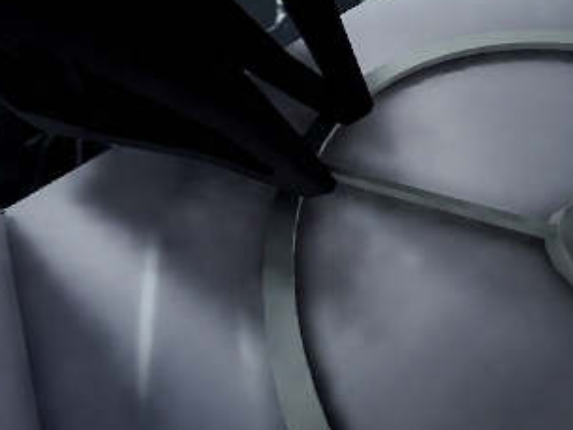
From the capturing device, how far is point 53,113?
0.07m

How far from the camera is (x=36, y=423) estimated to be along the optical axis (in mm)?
76

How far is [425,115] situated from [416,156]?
0.79 inches

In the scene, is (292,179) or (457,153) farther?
(457,153)

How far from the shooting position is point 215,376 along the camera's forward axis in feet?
0.26

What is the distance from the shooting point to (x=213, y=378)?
0.08m

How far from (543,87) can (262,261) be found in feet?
0.40

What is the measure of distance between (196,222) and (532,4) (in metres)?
0.17

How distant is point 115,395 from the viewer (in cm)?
7.5

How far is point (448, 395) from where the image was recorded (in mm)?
68

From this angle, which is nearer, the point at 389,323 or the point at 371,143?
the point at 389,323

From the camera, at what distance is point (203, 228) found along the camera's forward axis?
0.305 feet

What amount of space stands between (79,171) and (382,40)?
13.5 cm

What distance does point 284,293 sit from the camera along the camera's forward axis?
78 mm

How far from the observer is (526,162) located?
8.5 centimetres

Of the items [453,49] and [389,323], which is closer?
[389,323]

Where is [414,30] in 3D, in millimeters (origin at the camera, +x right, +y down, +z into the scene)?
(60, -86, 116)

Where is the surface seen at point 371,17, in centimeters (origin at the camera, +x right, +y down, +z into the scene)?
(4.0, -9.2, 11.7)

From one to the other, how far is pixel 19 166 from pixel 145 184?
0.14m

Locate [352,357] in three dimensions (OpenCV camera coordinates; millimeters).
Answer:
(18, 35, 75)
